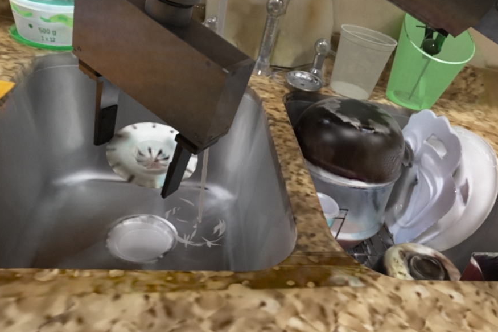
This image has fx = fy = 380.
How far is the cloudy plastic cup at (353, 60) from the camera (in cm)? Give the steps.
True size ≈ 9.3 cm
Endpoints: (336, 55), (382, 70)
Size in the image = √((382 − 336)² + (70 − 55)²) = 48 px
Depth = focal length × true size ÷ size in the image = 380 × 9.3 ÷ 48 = 73.6 cm
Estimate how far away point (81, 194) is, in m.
0.707
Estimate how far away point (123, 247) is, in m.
0.663
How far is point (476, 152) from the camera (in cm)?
67.7
